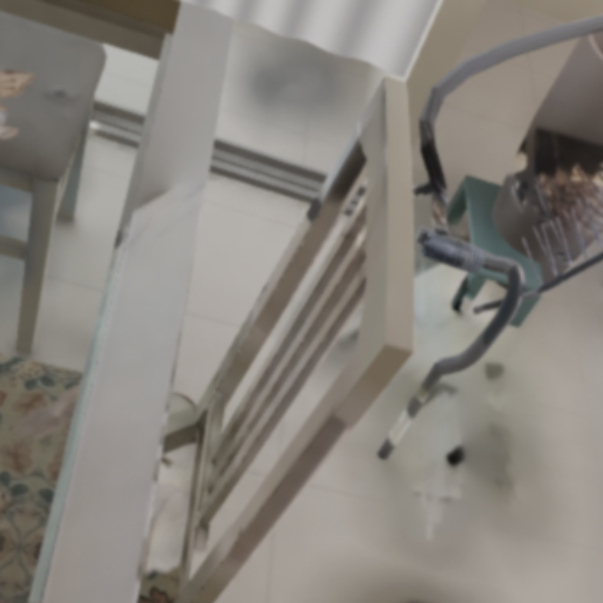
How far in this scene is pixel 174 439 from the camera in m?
1.384

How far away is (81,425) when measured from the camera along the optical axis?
1021mm

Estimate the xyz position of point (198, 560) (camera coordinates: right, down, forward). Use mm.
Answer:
(-129, 324, 1188)

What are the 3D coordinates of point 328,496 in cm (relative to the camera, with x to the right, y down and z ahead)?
(5.8, 42.1, 205.0)

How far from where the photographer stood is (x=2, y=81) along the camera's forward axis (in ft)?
4.415

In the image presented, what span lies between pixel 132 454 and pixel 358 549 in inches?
42.52

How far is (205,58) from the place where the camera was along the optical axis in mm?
1541

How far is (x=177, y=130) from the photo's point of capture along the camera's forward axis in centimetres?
140.0

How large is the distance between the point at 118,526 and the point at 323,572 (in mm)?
1052

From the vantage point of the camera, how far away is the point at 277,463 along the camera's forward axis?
37.85 inches

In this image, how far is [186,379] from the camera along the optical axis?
215.5 centimetres

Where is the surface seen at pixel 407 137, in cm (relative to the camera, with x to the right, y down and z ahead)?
(10.7, -16.1, 99.6)

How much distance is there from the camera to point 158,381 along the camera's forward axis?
1.082 m

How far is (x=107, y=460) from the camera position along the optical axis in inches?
39.02
